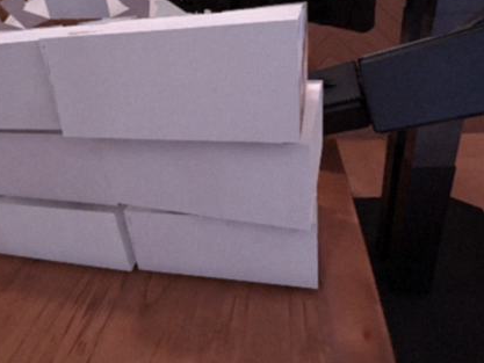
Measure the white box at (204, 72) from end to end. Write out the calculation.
Physical size: about 16.4 cm
Opposite edges: (47, 72), (307, 72)
Size in the image = 307 - 47 = 260 px
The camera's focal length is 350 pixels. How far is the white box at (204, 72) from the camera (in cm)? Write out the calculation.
Distance = focal length * physical size / size in the image = 350 * 16.4 / 260 = 22.1 cm
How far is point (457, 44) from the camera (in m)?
0.334
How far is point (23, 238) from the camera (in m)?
0.355
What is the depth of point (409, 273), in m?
0.808
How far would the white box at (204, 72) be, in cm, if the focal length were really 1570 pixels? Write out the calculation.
Distance = focal length * physical size / size in the image = 1570 * 16.4 / 260 = 99.0 cm
